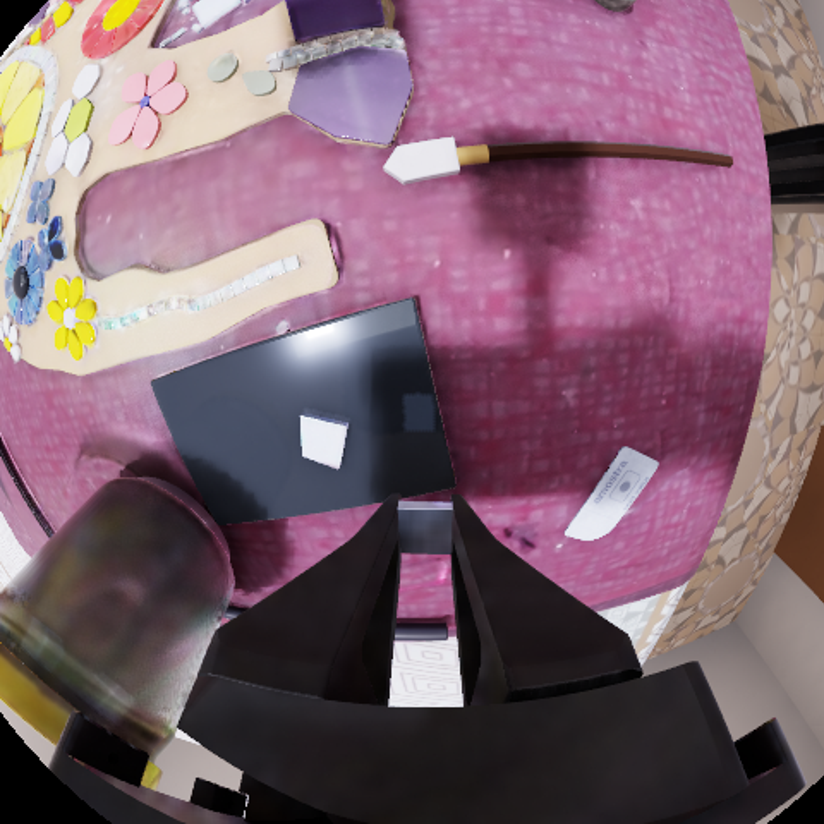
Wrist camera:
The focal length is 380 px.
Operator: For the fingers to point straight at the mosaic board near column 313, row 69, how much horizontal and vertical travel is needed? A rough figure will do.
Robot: left 2 inches; up 6 inches
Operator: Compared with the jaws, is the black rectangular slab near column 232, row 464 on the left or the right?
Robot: left
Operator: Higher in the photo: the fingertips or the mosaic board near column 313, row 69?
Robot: the mosaic board near column 313, row 69
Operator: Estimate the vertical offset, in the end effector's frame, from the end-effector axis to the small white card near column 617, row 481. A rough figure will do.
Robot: down 1 inch
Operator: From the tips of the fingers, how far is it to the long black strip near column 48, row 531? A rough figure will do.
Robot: 12 inches
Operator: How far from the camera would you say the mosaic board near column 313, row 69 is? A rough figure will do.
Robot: 4 inches
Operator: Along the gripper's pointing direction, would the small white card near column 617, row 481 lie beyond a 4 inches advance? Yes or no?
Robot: no
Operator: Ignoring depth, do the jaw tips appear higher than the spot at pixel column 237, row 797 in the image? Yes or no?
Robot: yes
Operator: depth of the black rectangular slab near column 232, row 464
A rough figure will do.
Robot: 6 inches
